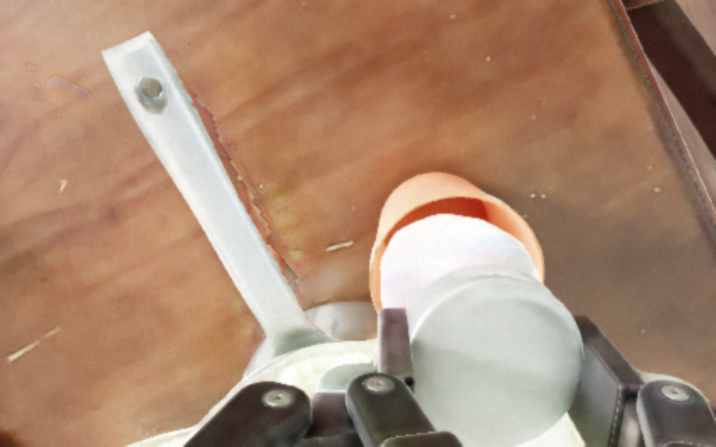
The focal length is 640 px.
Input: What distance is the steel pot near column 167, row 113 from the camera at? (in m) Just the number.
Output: 0.252
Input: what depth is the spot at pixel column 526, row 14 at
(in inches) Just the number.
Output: 13.0
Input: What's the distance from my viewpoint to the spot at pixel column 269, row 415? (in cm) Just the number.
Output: 10.8
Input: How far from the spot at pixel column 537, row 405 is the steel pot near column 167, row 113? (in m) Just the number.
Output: 0.178
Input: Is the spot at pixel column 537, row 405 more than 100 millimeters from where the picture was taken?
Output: Yes
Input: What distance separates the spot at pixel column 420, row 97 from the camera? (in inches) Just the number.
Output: 13.4
